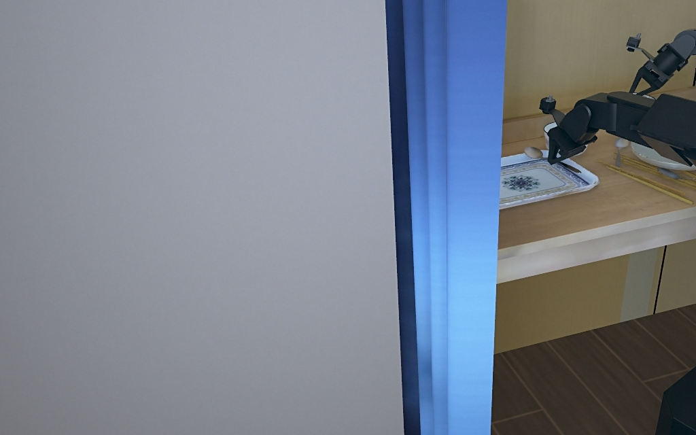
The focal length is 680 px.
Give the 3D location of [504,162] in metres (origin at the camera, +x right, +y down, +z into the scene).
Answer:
(0.387, -0.137, 1.673)

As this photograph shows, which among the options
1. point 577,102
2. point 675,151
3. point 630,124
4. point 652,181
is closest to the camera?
point 675,151

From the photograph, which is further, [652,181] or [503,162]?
[503,162]

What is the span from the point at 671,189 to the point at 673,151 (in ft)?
1.14

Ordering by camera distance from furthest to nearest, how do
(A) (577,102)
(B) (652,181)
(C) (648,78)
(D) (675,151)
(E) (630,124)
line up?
(C) (648,78)
(B) (652,181)
(A) (577,102)
(E) (630,124)
(D) (675,151)

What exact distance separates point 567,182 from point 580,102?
23.3cm

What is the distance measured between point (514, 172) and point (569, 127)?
0.23 meters

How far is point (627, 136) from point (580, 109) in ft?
0.39

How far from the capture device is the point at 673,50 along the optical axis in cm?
158.5

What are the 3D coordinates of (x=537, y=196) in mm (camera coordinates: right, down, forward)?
(426, -48, 1521)

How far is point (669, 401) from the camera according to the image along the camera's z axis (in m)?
1.62

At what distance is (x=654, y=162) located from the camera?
1568mm

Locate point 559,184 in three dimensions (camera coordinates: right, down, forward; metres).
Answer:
(0.489, -0.076, 1.564)

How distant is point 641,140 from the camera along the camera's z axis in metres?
1.28

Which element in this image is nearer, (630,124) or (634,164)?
(630,124)

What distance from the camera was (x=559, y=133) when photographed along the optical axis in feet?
4.81

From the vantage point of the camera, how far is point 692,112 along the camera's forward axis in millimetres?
1139

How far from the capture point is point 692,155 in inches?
44.17

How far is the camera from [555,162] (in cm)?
153.2

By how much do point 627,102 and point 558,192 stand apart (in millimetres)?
263

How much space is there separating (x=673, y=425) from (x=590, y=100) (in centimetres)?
80.2

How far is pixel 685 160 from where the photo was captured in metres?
1.19
